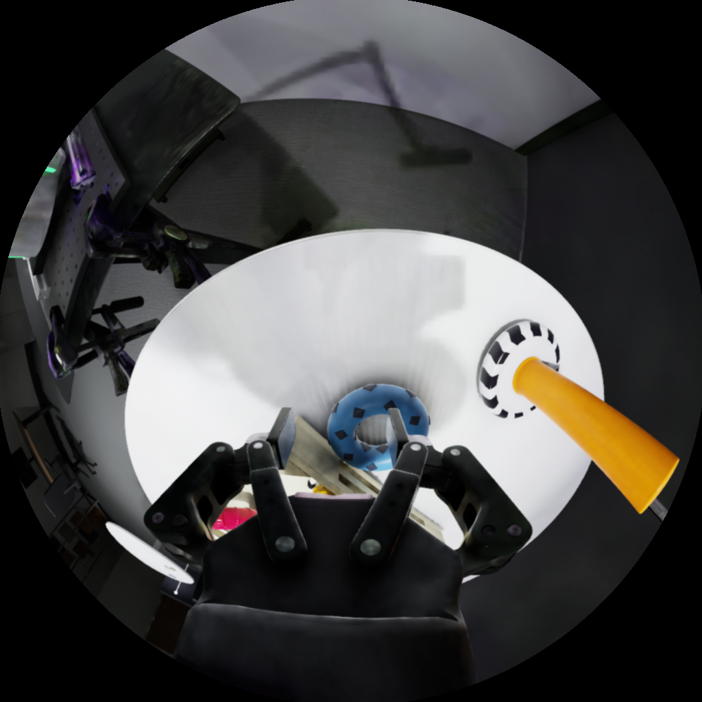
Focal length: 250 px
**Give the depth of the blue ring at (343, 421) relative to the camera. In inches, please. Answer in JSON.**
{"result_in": 8.0}

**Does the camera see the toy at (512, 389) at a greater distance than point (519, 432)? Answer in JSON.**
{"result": false}

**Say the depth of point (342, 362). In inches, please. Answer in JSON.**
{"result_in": 8.5}

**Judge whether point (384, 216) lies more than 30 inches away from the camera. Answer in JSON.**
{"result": true}

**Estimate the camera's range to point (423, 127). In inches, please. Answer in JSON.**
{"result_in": 36.8}

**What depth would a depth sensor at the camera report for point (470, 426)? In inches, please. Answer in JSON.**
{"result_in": 9.5}

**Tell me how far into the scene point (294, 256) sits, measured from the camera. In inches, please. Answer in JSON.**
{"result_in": 7.4}

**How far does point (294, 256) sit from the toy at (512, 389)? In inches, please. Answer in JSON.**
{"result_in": 9.1}

